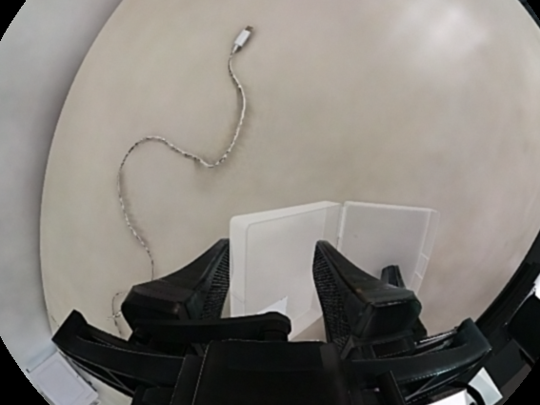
how far do the fingers have to go forward to get to pixel <489, 222>
1: 13.0 cm
2: 2.8 cm
3: 6.1 cm
Answer:
2
Could you tell me the side and height adjustment to line the gripper up with the earphone cable?
1: left: 2.5 cm and down: 16.0 cm
2: right: 2.5 cm and up: 16.0 cm
3: left: 2.5 cm and up: 16.0 cm
4: right: 2.5 cm and down: 16.0 cm
Answer:
3
Is pixel <489, 222> located at the right of the gripper, in this picture?
1: Yes
2: No
Answer:
1
How far must I translate sideways so my jaws align with pixel <315, 10>?
1: left: 3.9 cm
2: right: 3.9 cm
Answer:
2
if the hand moves 4.1 cm straight ahead, does it still fall short of the earphone cable
1: Yes
2: No
Answer:
1
How far is it, along the gripper's heading, from the fingertips to pixel <315, 10>?
1: 4.6 cm
2: 9.5 cm
Answer:
2
How far should the fingers shift up or down, in the wrist frame, to be in line with pixel <315, 10>?
1: up: 18.7 cm
2: down: 18.7 cm
Answer:
1
